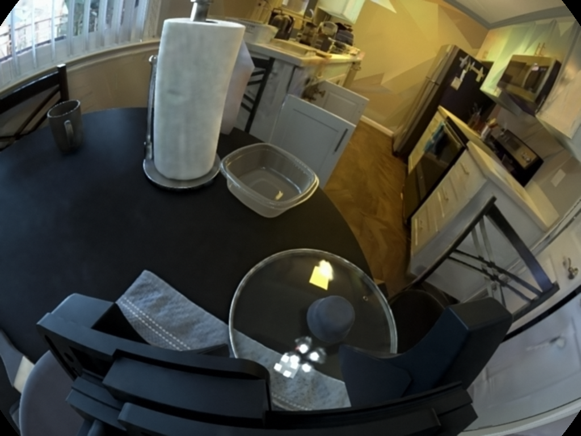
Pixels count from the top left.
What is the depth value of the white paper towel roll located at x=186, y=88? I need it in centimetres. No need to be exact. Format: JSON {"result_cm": 29}
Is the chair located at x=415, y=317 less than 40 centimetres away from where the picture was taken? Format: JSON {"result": false}
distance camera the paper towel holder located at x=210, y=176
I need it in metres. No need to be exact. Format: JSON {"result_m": 0.45}
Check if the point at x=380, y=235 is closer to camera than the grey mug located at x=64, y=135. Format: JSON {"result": false}
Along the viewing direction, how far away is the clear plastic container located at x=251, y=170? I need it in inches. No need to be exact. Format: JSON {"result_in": 20}
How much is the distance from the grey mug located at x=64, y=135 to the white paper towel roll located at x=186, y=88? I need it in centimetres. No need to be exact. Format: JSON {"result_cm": 35}
